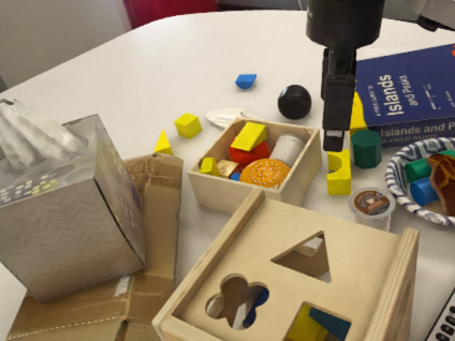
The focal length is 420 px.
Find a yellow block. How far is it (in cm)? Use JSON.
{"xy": [339, 178], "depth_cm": 51.9}
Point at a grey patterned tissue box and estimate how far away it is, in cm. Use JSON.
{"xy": [48, 191], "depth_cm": 34.4}
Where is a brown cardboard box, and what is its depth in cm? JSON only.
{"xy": [158, 181], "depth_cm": 54.4}
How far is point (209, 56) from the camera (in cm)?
96.3
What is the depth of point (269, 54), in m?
0.92
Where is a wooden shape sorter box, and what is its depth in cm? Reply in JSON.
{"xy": [381, 325], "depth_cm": 24.7}
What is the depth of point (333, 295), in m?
0.28
